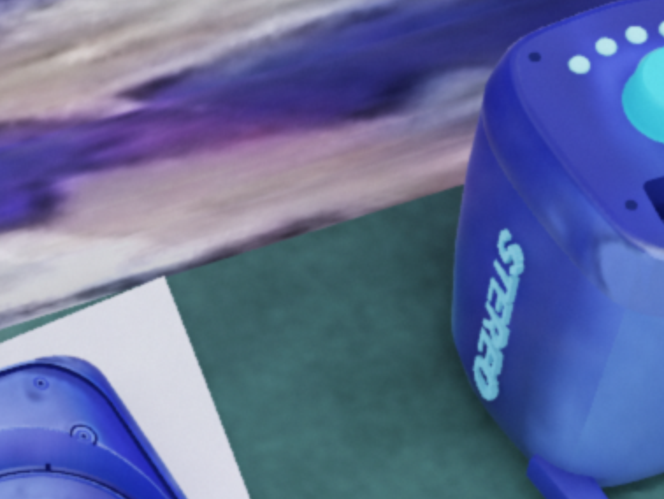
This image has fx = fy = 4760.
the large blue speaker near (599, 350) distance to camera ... 2.34 metres.
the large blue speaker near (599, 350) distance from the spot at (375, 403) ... 0.19 metres.
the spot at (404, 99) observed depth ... 2.54 metres.
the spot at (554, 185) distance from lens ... 2.30 metres.
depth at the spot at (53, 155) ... 2.44 metres.
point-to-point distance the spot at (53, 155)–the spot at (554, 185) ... 0.28 metres.
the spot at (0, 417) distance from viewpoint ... 2.34 metres.
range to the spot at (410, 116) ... 2.56 metres.
